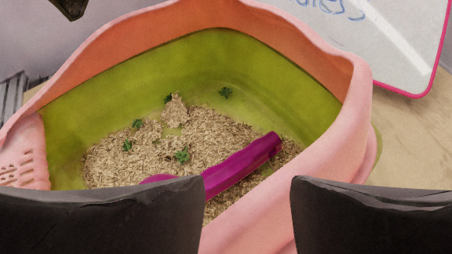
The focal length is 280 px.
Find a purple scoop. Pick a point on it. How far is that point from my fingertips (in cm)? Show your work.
Where the fingertips would meet: pixel (248, 168), depth ~ 8.7 cm
Purple scoop: pixel (213, 178), depth ~ 25.1 cm
Ahead = object depth - fingertip depth = 25.1 - 8.7 = 16.4 cm
Right of the fingertips ~ -3.4 cm
Down from the fingertips ~ 5.1 cm
Straight-line distance = sqrt(ahead**2 + right**2 + down**2) = sqrt(16.4**2 + (-3.4)**2 + 5.1**2) = 17.5 cm
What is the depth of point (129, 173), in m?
0.289
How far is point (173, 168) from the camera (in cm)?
29.6
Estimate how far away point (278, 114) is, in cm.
35.0
